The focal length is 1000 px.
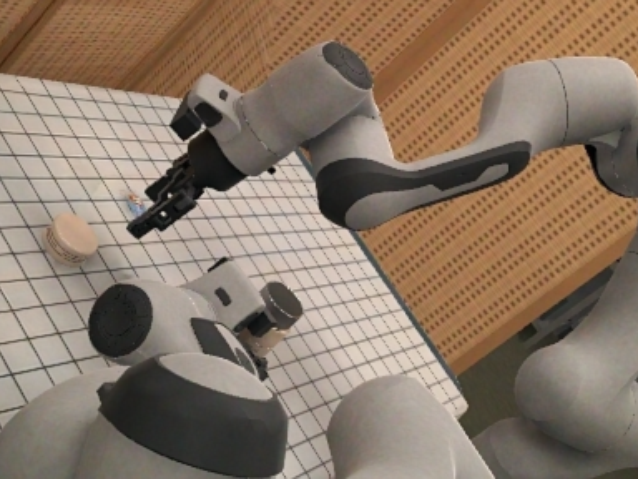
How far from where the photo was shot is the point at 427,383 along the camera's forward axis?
5.744ft

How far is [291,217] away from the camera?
5.827 ft

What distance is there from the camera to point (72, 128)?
143.9 centimetres

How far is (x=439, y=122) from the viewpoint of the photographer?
241.4cm

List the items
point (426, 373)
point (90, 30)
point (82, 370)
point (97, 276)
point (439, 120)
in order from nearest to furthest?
point (82, 370)
point (97, 276)
point (426, 373)
point (90, 30)
point (439, 120)

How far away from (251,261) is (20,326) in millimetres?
520

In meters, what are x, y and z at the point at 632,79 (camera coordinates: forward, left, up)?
(1.203, -0.378, 0.193)

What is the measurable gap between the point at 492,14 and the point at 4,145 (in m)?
1.377

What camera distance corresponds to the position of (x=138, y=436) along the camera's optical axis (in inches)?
20.27

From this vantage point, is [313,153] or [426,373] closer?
[313,153]

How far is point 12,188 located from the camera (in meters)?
1.252

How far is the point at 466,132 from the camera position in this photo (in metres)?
2.387

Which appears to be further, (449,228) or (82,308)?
(449,228)

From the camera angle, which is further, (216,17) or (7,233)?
(216,17)

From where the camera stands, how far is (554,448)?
4.199 feet

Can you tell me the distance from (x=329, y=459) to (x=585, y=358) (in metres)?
0.399

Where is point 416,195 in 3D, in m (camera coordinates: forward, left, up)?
(1.141, -0.111, 0.050)

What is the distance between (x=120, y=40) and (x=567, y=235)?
3.585 feet

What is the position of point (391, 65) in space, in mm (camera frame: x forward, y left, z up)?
(2428, -176, 423)

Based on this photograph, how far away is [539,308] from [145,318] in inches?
63.15

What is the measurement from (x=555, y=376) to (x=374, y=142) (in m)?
0.345

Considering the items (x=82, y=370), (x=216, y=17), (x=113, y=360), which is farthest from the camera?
(x=216, y=17)

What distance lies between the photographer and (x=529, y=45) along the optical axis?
7.540 feet
